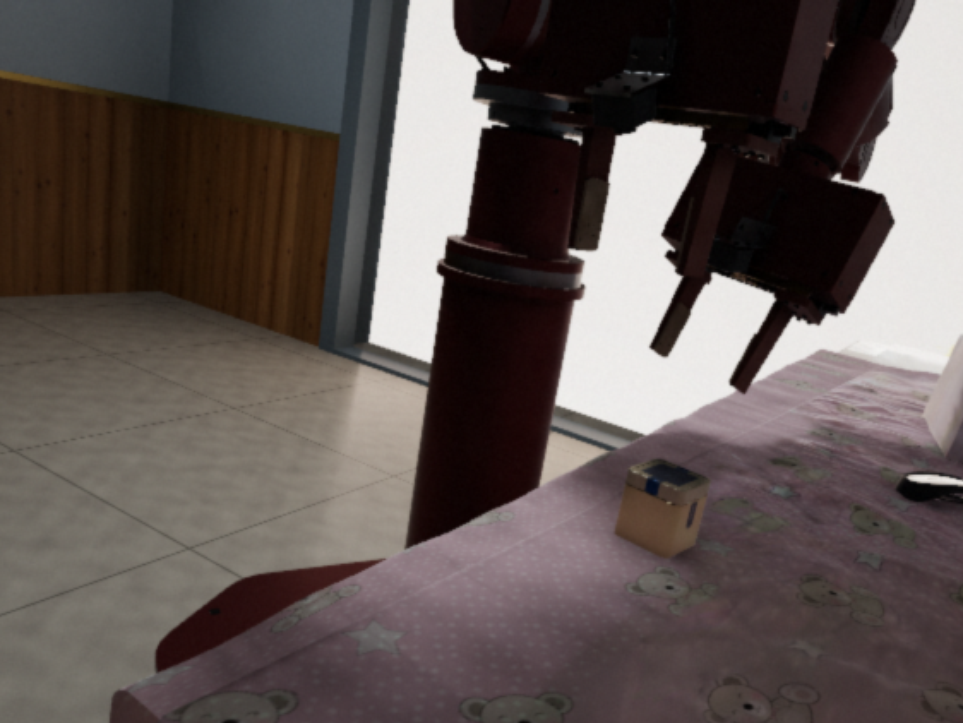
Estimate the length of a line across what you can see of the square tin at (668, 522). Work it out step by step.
True span ≈ 6.0 cm
Edge pixels: (618, 512), (699, 529)
Apparent span = √((699 − 618)² + (529 − 512)²) = 83 px
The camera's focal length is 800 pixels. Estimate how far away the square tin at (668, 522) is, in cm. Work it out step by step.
Distance = focal length × true span ÷ apparent span = 800 × 6.0 ÷ 83 = 57.8 cm
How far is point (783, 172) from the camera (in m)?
0.564
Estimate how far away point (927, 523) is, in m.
0.729
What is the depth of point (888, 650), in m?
0.489
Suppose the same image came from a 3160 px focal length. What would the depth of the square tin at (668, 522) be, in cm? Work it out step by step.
Distance = focal length × true span ÷ apparent span = 3160 × 6.0 ÷ 83 = 228.4 cm
